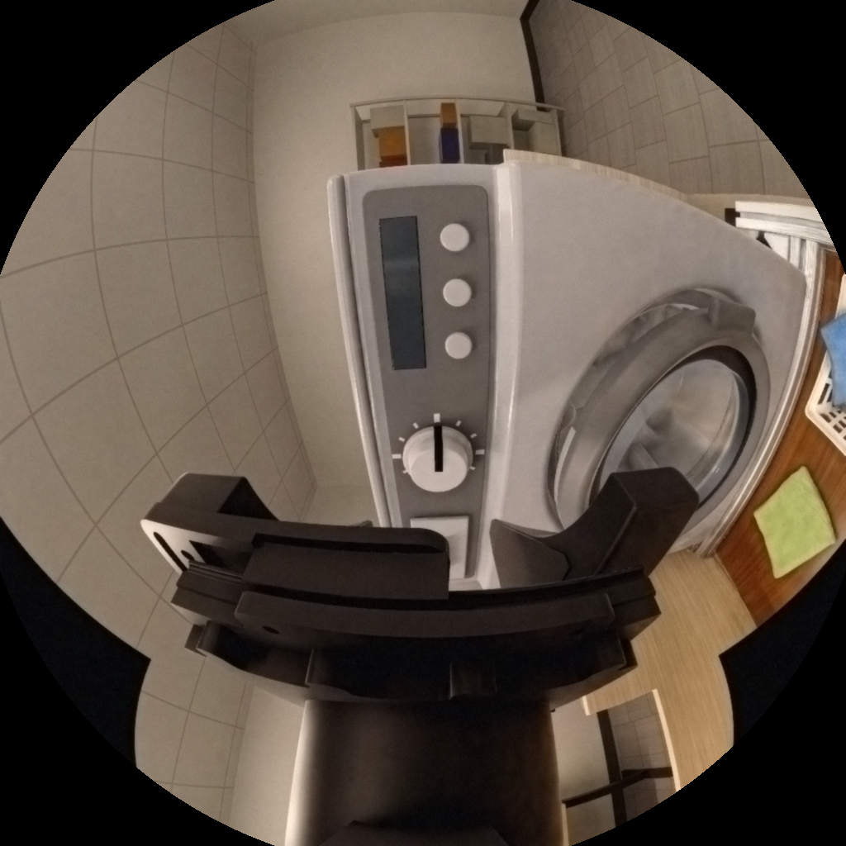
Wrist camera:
> Gripper needs to go left or right to reach the green cloth at 759,517? Reply in plain English.
That's right.
> Is the green cloth at 759,517 still farther away than 0.03 m along the line the tool tip is pointing?
no
> Is the tool tip left of the spot at pixel 563,168?
yes
> Tell me whether the green cloth at 759,517 is above or below the gripper axis in the wrist view, and how far. Reply in plain English.
0.082 m down in the wrist view.
> What is the full left/right, up/down, forward/back move of the jaws toward the washing machine dial at 430,459? Reply in plain English.
0.000 m to the left, 0.008 m up and 0.050 m forward in the hand's frame.
> For the hand to aim right at the spot at pixel 608,266, up or down according to its camera? Reply in plain English.
Head up to aim at the spot at pixel 608,266.
> Estimate how far the spot at pixel 368,415 sits to the left or right of the gripper tips. Reply in plain English.
0.043 m to the left.
> lateral offset of the spot at pixel 608,266 from the gripper fingers? Reply in plain English.
My estimate is 0.099 m to the right.
